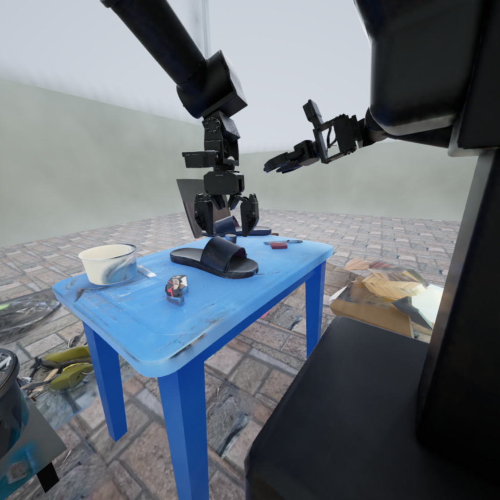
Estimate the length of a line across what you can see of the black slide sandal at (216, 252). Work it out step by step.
Real size ~ 9.9 cm
Endpoints: (210, 273), (221, 237)
Size in pixels = sqrt((221 - 210)**2 + (273 - 237)**2) = 38 px
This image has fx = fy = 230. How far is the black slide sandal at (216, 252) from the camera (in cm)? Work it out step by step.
Depth = focal length * real size / size in pixels = 230 * 9.9 / 38 = 59.9 cm
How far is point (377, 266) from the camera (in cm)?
104.4
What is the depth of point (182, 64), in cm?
40.8
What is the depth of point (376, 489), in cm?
36.0
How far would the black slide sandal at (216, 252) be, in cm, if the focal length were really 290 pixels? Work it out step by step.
Depth = focal length * real size / size in pixels = 290 * 9.9 / 38 = 75.6 cm
